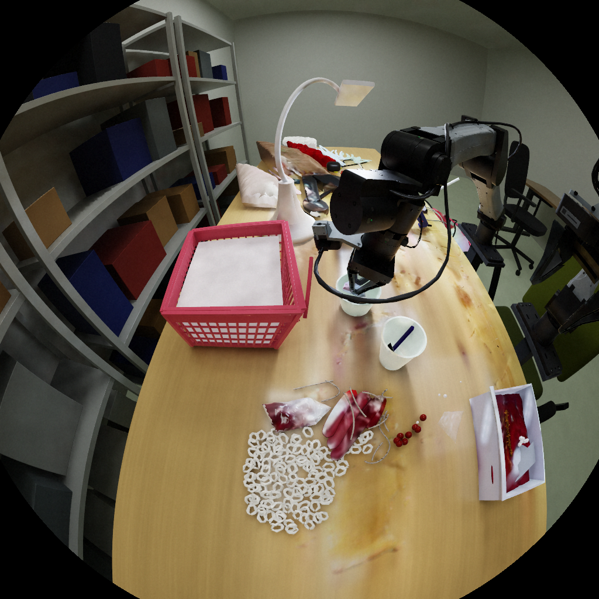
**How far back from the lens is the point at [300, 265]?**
54.4 cm

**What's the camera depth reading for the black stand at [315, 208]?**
68.0 cm

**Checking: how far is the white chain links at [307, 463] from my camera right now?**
26.7 cm

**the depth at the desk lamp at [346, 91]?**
44.0 cm

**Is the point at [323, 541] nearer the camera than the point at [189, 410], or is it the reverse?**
the point at [323, 541]

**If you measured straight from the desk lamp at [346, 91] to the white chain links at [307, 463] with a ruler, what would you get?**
80.6 cm

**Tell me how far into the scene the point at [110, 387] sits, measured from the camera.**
56.5 cm

